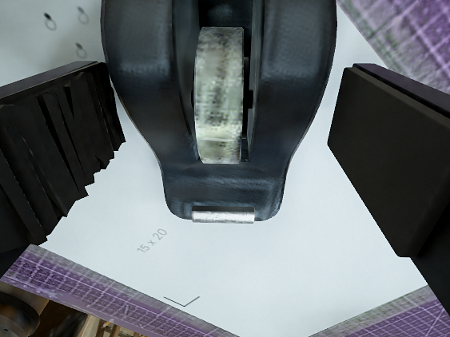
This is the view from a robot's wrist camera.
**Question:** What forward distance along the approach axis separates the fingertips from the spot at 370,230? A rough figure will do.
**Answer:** 3 cm

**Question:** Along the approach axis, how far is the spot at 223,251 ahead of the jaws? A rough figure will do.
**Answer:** 3 cm

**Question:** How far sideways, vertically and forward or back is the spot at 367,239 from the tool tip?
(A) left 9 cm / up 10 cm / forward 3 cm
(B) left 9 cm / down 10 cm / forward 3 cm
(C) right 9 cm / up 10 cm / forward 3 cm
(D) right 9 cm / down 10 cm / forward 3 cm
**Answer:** D

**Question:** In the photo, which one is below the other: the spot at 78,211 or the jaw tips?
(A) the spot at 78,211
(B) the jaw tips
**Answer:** A

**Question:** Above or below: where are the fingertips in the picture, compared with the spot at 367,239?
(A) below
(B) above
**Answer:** B

